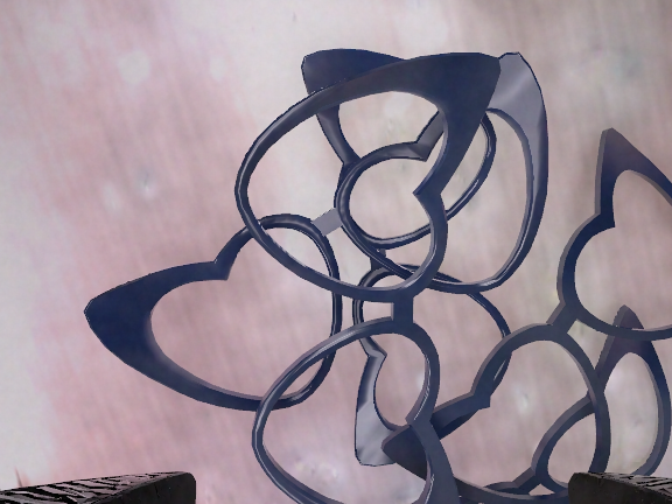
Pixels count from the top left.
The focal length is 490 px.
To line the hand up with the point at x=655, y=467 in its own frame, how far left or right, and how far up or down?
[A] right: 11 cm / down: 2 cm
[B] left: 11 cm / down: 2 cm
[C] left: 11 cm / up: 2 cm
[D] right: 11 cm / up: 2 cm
A
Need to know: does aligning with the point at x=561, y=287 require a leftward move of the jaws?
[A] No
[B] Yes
A
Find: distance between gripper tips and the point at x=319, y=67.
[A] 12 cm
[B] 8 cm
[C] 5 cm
A
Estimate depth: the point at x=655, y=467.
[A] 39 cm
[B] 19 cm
B
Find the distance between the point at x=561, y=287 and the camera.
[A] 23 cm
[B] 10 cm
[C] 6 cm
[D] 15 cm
D
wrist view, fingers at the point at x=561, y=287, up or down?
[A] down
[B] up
B
